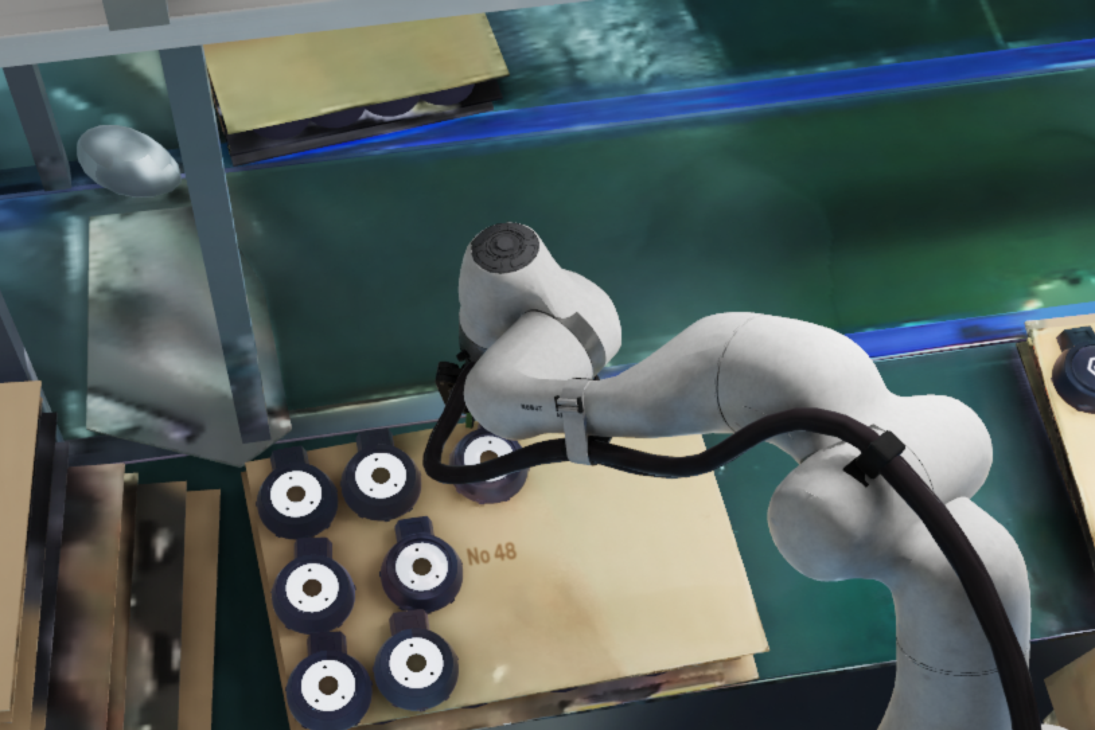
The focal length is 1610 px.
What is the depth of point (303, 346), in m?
2.081
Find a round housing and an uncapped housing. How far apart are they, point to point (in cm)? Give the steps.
Round housing: at (277, 506), depth ≈ 185.3 cm
Uncapped housing: at (413, 629), depth ≈ 178.8 cm
Difference in the image plane ≈ 21.0 cm
Depth difference = 185.3 − 178.8 = 6.5 cm
Distance = √(difference in the image plane² + depth difference²) = √(21.0² + 6.5²) = 22.0 cm
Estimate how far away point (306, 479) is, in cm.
186.8
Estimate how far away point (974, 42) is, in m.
2.323
